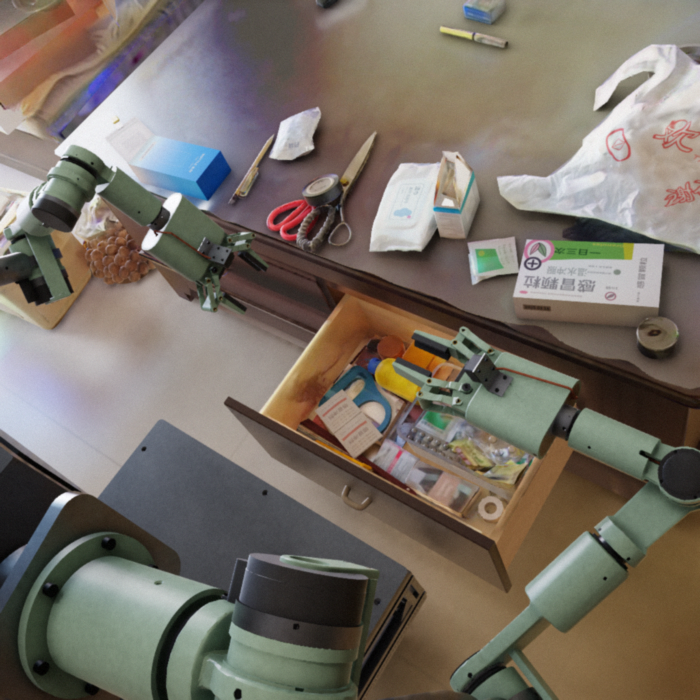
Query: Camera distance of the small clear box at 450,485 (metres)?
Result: 1.2
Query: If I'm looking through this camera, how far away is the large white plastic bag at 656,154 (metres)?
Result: 1.0
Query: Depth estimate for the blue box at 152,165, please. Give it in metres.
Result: 1.4
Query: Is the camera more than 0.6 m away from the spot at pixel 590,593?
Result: yep
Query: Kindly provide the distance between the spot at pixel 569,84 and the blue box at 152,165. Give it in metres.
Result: 0.7
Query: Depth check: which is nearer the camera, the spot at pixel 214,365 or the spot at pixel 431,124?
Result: spot at pixel 431,124
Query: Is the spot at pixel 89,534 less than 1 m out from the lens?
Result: yep
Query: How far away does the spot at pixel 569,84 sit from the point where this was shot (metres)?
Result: 1.2
